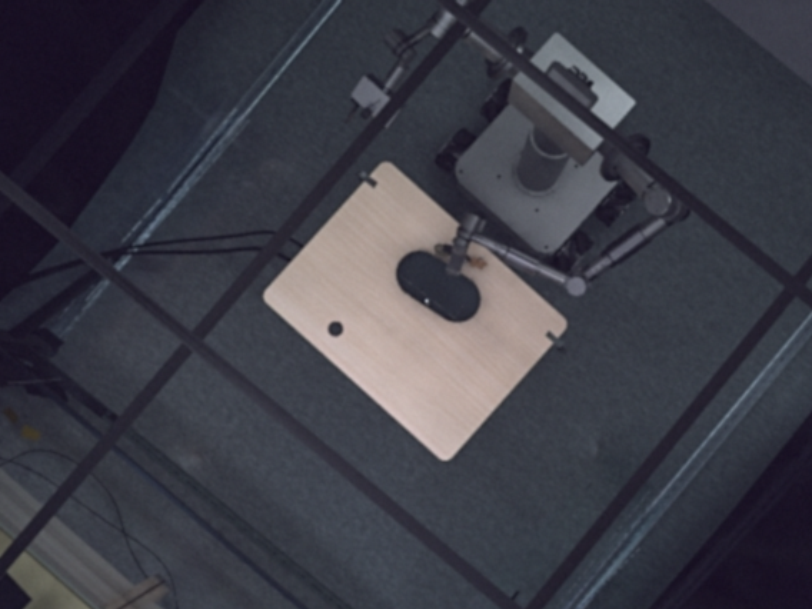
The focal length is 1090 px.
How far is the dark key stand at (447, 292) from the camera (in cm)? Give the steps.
True size ≈ 30.3 cm
Edges: (399, 260), (477, 312)
Size in the image = √((477 - 399)² + (312 - 260)²) = 94 px
Distance = focal length × true size / size in the image = 1090 × 30.3 / 94 = 351.4 cm
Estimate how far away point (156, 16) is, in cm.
315.3
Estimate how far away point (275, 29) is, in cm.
433.0
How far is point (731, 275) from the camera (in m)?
4.30
